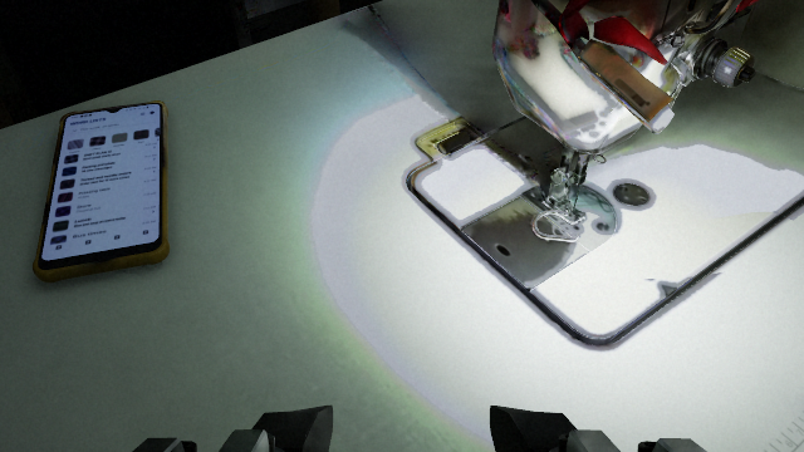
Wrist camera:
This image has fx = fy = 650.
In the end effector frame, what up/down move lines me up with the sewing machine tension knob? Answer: up by 140 mm
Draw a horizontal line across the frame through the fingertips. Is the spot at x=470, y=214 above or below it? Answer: above
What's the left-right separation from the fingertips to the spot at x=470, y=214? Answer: right by 43 mm
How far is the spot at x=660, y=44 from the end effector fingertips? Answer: 219 mm
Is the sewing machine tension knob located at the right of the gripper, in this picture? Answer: yes
